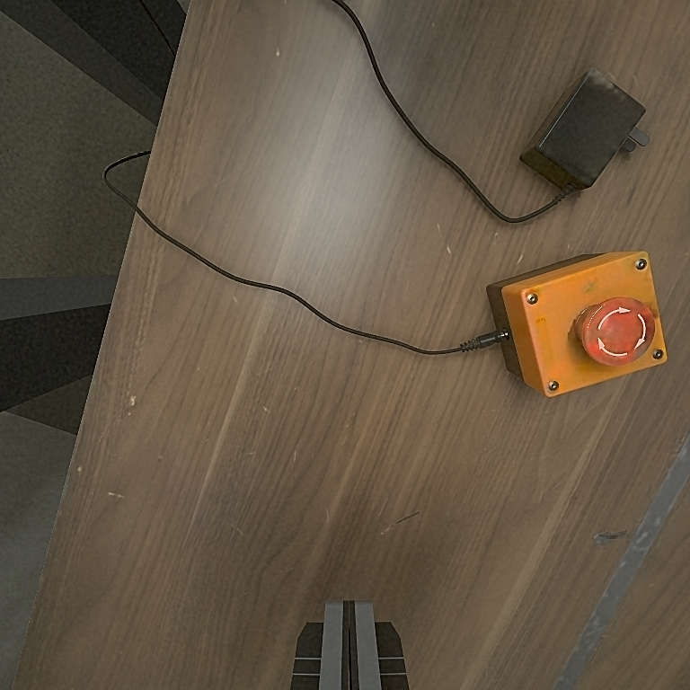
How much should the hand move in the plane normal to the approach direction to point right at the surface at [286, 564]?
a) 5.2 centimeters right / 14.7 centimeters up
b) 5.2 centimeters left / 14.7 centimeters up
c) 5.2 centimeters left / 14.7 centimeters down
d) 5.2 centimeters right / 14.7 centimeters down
c
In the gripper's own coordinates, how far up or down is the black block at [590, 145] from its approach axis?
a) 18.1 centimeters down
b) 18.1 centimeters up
b
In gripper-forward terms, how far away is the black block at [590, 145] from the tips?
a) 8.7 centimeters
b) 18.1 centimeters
b
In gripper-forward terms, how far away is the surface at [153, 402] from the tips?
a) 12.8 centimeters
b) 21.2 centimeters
b
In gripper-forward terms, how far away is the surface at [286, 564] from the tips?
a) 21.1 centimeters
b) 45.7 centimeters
a
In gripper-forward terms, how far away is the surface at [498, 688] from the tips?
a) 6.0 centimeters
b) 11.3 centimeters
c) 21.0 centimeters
c
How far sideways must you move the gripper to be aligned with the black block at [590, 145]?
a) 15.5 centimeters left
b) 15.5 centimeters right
b
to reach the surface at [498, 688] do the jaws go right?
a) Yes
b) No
a
